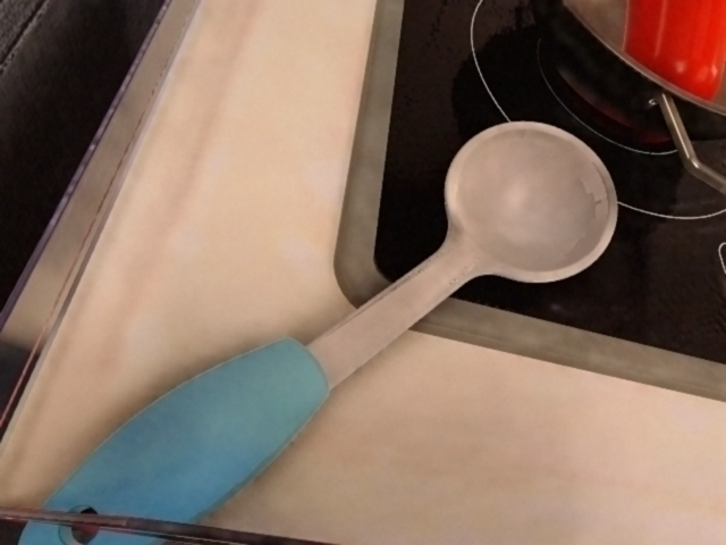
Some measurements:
Prompt: Can you tell how far the spoon @ (x=239, y=407) is from the camera? Round it. Don't use digits.
Response: Nine centimetres

Prompt: What depth would a depth sensor at the camera report for point (x=44, y=413)? Round it. Don't use digits.
Response: Nine centimetres

Prompt: Now determine: point (x=307, y=323) or point (x=16, y=451), which is farther from the camera?
Response: Point (x=307, y=323)

Prompt: what is distance of point (x=491, y=385) to the camera
Round it. Don't use digits.
Response: Eleven centimetres

Prompt: Of point (x=40, y=147) and point (x=404, y=479), which lies nearer to the camera?
Response: Point (x=404, y=479)

Prompt: distance from camera to point (x=243, y=438)? Round it. Don't use digits.
Response: Eight centimetres

